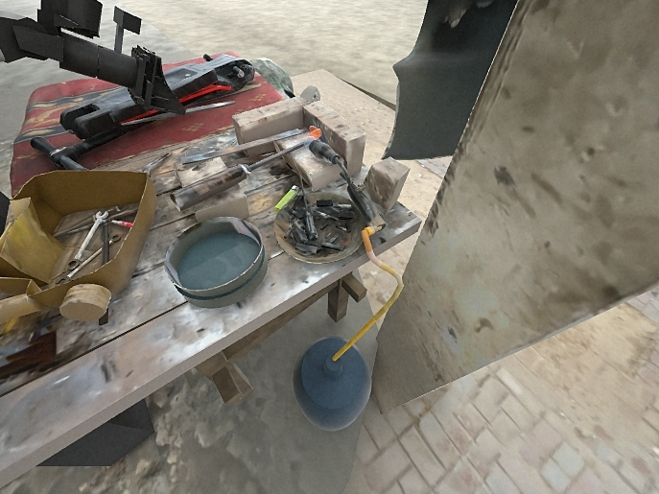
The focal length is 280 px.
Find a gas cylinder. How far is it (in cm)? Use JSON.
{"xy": [336, 389], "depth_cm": 74.0}
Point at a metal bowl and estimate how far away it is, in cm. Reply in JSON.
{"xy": [356, 238], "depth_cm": 52.0}
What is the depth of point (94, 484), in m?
0.870
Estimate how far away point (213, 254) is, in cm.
48.2
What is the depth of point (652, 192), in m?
0.261
